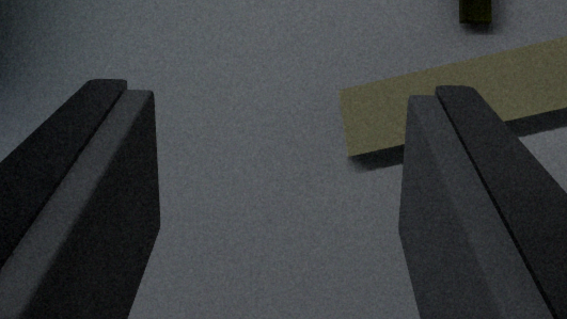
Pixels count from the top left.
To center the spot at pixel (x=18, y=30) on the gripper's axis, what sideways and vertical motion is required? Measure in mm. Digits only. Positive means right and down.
[-86, +22]
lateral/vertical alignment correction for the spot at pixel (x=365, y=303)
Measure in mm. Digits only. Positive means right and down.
[+22, +98]
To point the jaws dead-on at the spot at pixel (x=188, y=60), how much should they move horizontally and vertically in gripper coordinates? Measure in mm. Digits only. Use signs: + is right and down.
[-33, +30]
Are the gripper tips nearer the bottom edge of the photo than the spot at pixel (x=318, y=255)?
no
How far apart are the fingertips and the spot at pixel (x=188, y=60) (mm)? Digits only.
159
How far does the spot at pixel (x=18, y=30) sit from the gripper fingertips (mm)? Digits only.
181
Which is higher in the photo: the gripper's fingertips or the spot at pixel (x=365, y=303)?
the gripper's fingertips
